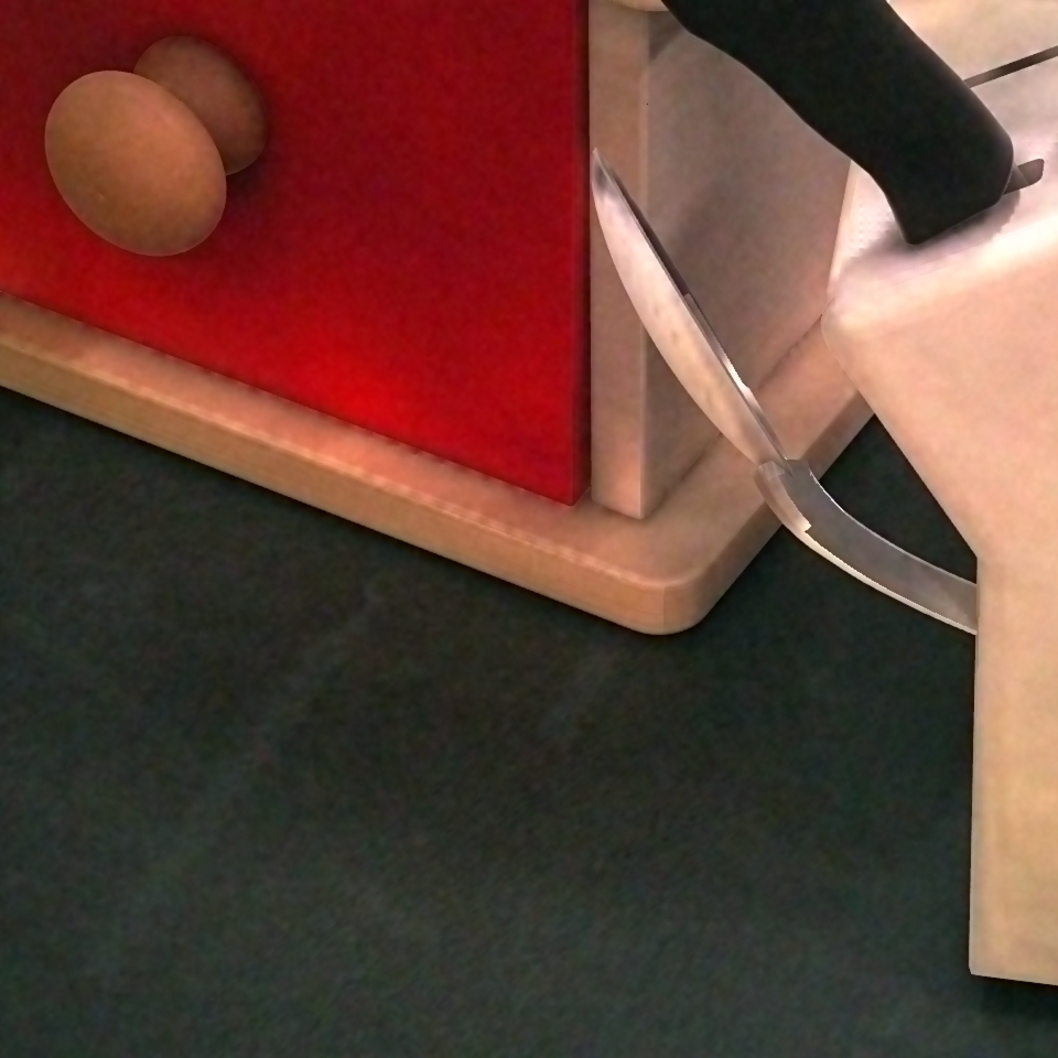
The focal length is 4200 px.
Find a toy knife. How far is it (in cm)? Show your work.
Position in the image: (865, 108)
Opposite edges: (811, 127), (909, 27)
Apparent size = sqrt((909 - 811)^2 + (127 - 27)^2) = 140 px
Actual size: about 1.5 cm
Depth = focal length * actual size / apparent size = 4200 * 1.5 / 140 = 45.0 cm
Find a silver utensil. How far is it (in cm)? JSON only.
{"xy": [664, 281], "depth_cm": 44.6}
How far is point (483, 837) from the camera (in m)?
0.528
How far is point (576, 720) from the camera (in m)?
0.545
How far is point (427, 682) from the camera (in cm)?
54.9
